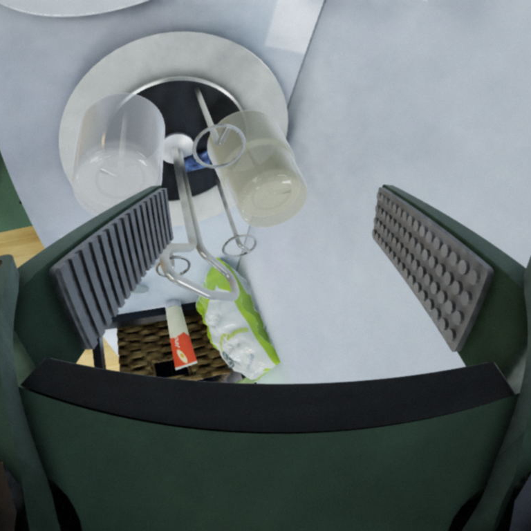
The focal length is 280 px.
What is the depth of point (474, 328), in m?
0.047
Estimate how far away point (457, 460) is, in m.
0.014
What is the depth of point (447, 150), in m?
0.149
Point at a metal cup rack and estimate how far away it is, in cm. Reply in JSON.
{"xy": [191, 131], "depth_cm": 29.0}
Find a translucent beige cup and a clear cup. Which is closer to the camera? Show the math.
Translucent beige cup: pixel (257, 175), depth ≈ 22.4 cm
Clear cup: pixel (104, 146), depth ≈ 14.9 cm
Compare the depths: 14.9 < 22.4
Closer: clear cup
